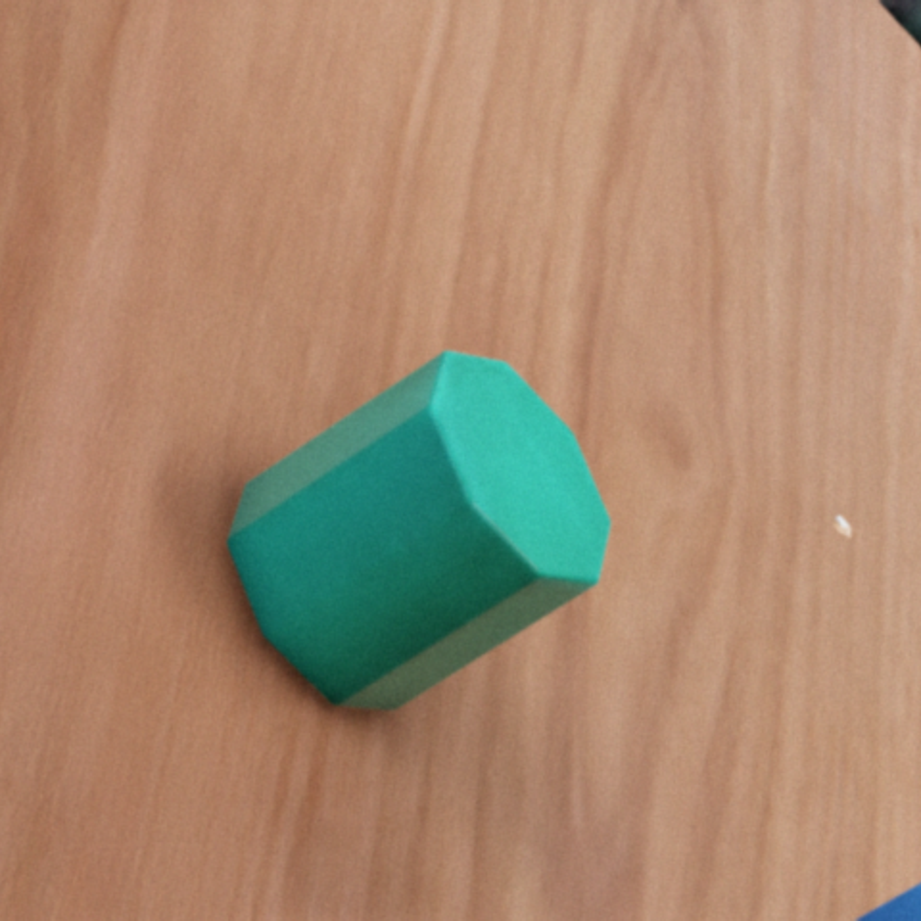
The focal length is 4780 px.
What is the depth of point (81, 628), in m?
0.65
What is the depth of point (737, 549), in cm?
81.8
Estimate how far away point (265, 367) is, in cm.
72.4
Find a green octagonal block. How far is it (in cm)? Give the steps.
Position in the image: (465, 532)
Endpoints: (261, 630), (573, 434)
Size in the image = √((573 − 261)² + (630 − 434)²) = 368 px
Physical size ≈ 5.5 cm
Depth = focal length × physical size / size in the image = 4780 × 5.5 / 368 = 71.4 cm
